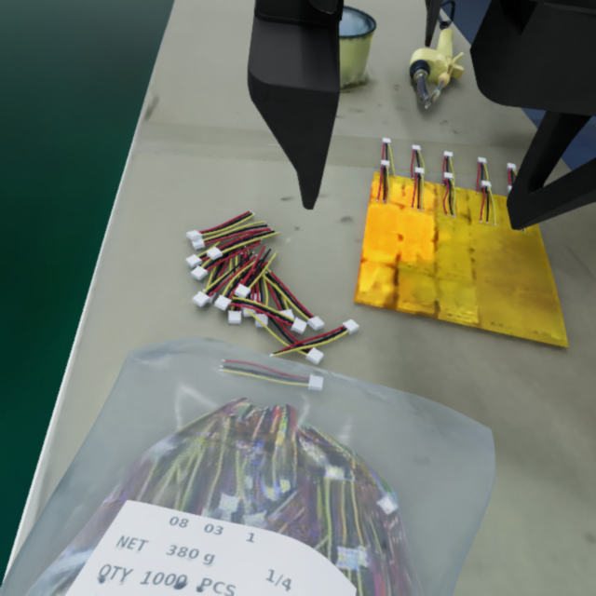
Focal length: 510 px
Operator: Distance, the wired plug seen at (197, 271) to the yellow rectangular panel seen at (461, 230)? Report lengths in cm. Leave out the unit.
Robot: 17.8
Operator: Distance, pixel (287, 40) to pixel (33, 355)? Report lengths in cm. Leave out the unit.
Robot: 20.1
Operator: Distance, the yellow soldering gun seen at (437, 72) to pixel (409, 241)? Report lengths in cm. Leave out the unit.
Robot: 27.0
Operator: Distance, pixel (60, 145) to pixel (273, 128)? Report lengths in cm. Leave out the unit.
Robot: 31.0
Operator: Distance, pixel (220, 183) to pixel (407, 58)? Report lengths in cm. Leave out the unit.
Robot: 32.6
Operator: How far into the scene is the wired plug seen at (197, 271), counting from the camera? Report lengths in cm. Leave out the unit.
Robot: 28.1
